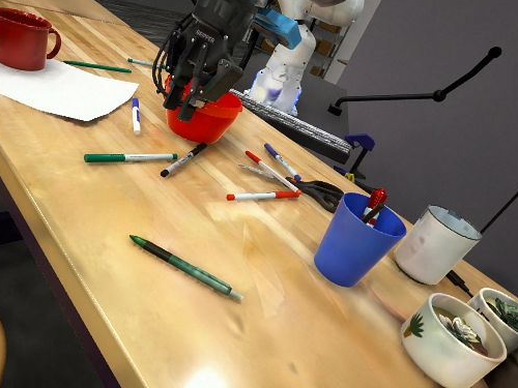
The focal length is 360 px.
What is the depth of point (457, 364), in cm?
34.6
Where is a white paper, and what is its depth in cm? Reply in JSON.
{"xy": [63, 86], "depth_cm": 63.3}
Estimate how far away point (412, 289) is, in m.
0.49
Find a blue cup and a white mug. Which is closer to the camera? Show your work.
Blue cup: at (360, 241), depth ≈ 40.0 cm
White mug: at (418, 260), depth ≈ 49.4 cm
Depths: 40.0 < 49.4
Closer: blue cup
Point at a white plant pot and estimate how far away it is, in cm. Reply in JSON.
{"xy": [430, 341], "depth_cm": 36.1}
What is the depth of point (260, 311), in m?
0.36
